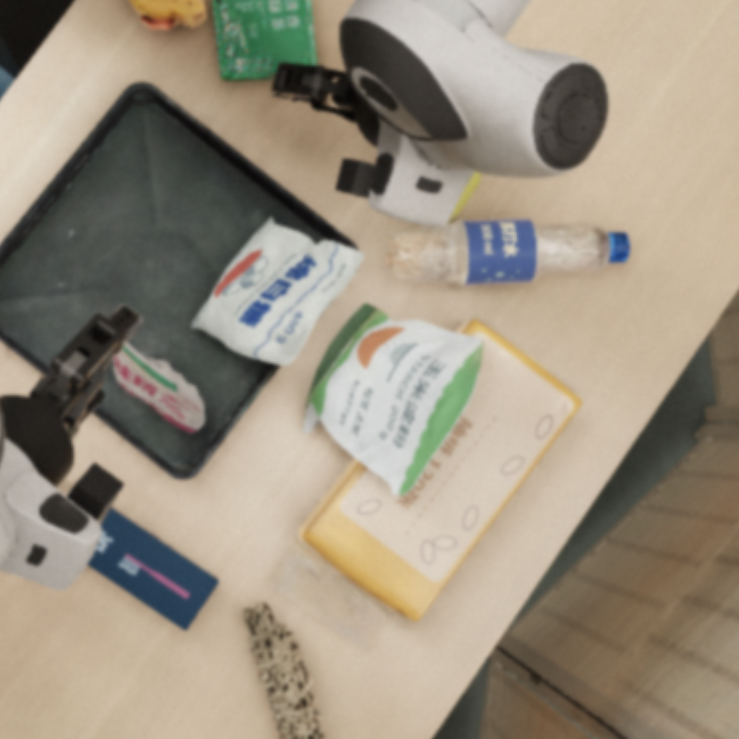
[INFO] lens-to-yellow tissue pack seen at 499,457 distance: 1.22 m
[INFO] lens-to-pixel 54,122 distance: 1.27 m
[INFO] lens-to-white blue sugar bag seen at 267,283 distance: 1.18 m
